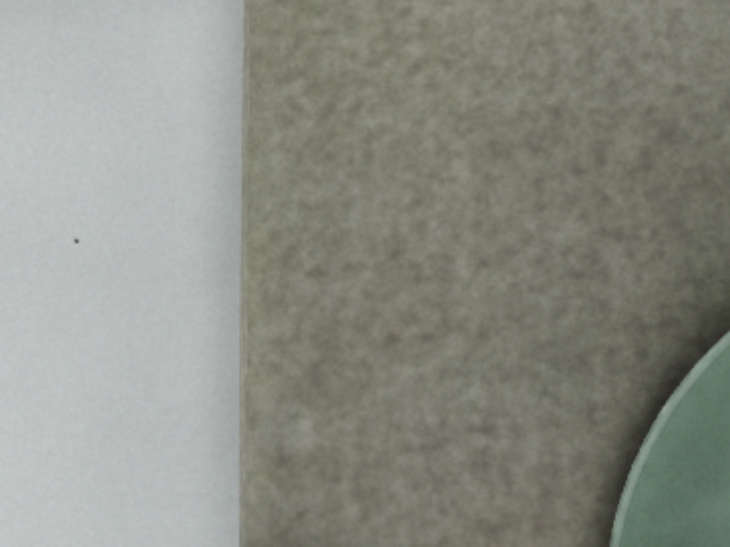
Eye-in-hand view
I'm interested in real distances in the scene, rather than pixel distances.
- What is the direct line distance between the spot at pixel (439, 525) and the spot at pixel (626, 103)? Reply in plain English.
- Around 4.5 in, point to point.
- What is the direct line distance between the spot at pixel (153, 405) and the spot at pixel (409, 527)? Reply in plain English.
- Around 4.2 in, point to point.
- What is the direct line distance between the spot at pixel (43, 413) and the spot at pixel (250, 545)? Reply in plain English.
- Around 4.1 in, point to point.
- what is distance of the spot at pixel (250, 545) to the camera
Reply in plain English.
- Depth: 5.8 in.
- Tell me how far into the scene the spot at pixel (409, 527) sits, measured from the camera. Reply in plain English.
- It's roughly 5.4 in from the lens.
